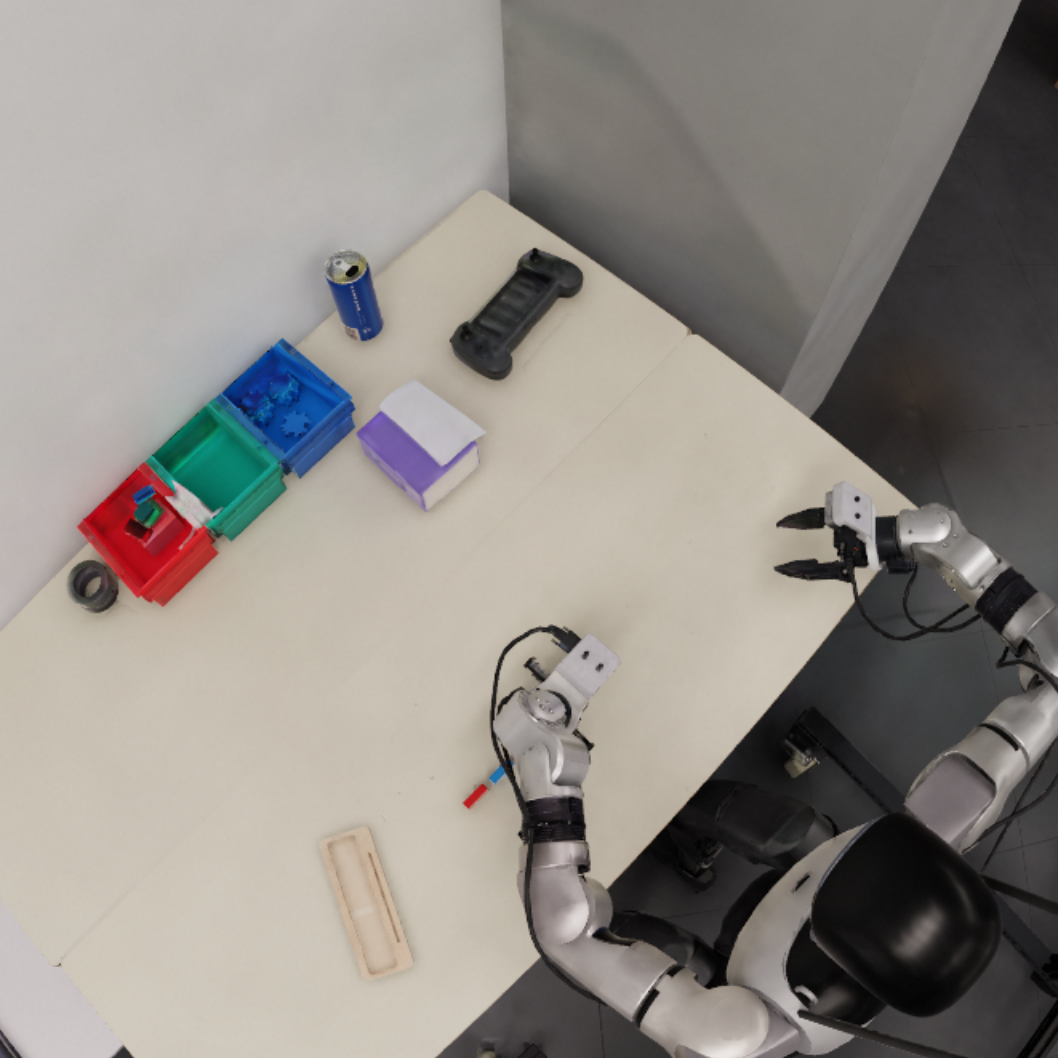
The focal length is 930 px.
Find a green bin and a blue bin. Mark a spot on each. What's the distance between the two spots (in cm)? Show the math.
Green bin: at (213, 476), depth ~ 124.1 cm
Blue bin: at (317, 391), depth ~ 123.4 cm
Difference in the image plane ~ 18.1 cm
Depth difference = 124.1 - 123.4 = 0.7 cm
Straight-line distance = sqrt(difference in the image plane**2 + depth difference**2) = sqrt(18.1**2 + 0.7**2) = 18.1 cm
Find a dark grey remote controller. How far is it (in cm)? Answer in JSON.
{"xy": [522, 288], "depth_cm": 122.9}
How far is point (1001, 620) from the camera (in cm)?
78.7
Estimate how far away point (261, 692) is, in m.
1.15
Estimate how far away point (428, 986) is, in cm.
101.6
